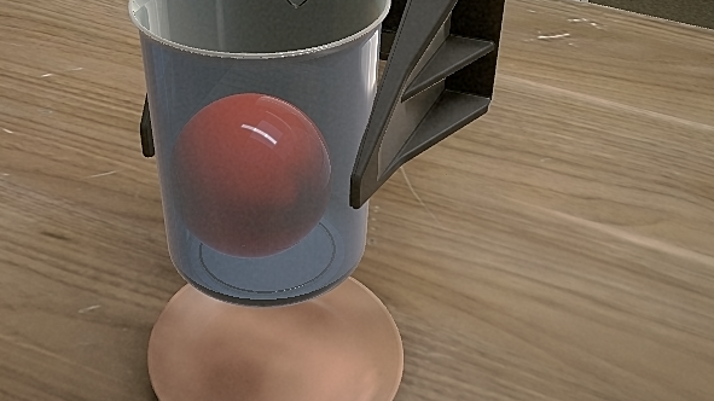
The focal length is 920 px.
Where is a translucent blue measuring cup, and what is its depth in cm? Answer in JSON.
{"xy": [228, 47], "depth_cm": 31.2}
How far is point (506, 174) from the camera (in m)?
0.47
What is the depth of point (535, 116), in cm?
50.3
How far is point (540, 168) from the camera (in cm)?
46.9
